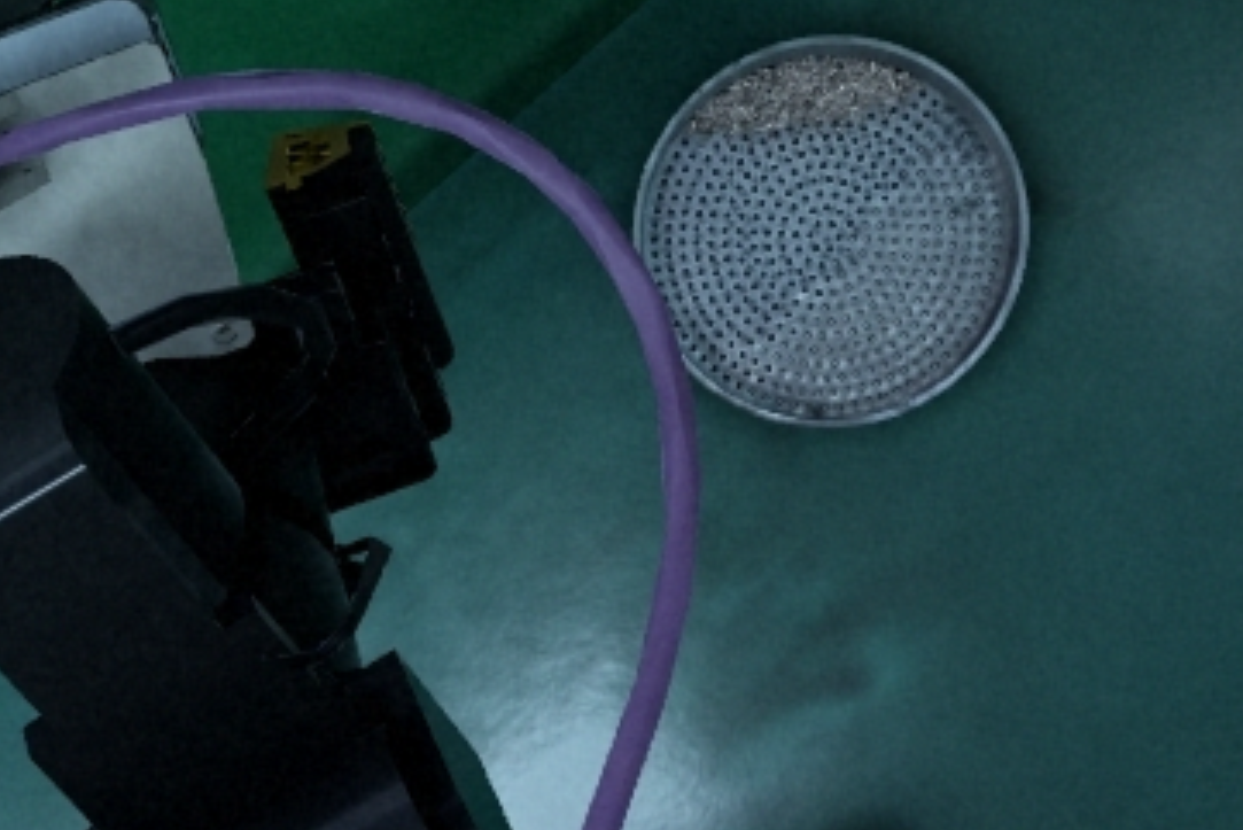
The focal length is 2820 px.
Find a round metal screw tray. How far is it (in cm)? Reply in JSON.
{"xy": [852, 311], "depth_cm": 85.4}
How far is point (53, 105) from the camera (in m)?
0.572
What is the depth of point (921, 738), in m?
0.858
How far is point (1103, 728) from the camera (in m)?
0.850
